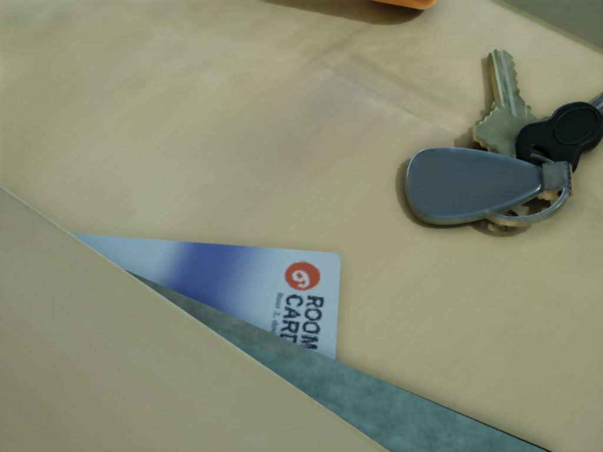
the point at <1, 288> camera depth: 22 cm
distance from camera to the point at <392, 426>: 24 cm
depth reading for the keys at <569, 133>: 30 cm
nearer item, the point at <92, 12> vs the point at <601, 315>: The point at <601, 315>
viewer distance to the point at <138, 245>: 27 cm
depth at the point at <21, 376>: 21 cm
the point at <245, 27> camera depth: 33 cm
